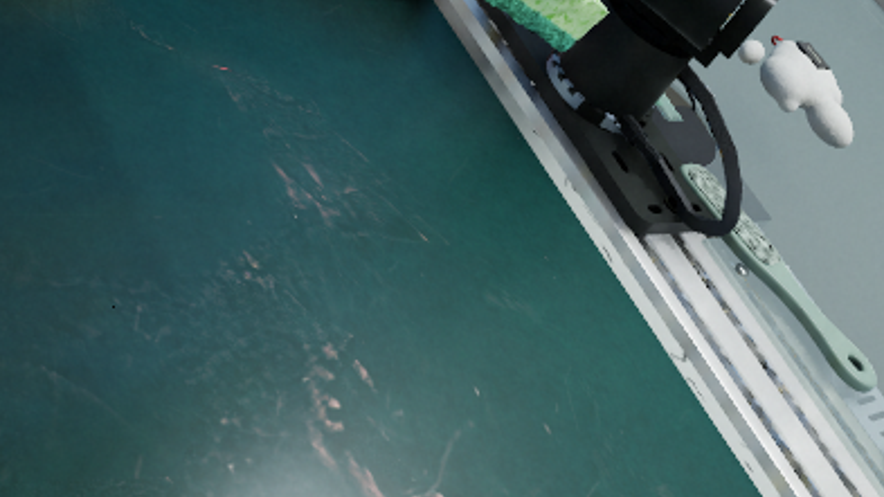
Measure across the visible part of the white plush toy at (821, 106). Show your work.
Physical size ≈ 9.0 cm
Opposite edges: (773, 49), (850, 141)
Apparent size = √((850 − 773)² + (141 − 49)²) = 120 px
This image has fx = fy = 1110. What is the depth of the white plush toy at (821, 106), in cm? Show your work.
Distance from the camera = focal length × physical size ÷ apparent size = 1110 × 9.0 ÷ 120 = 83.2 cm
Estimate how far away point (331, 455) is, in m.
0.396
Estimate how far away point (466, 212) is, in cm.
53.1
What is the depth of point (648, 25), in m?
0.599
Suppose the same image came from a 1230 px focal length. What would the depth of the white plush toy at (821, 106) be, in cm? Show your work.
Distance from the camera = focal length × physical size ÷ apparent size = 1230 × 9.0 ÷ 120 = 92.2 cm
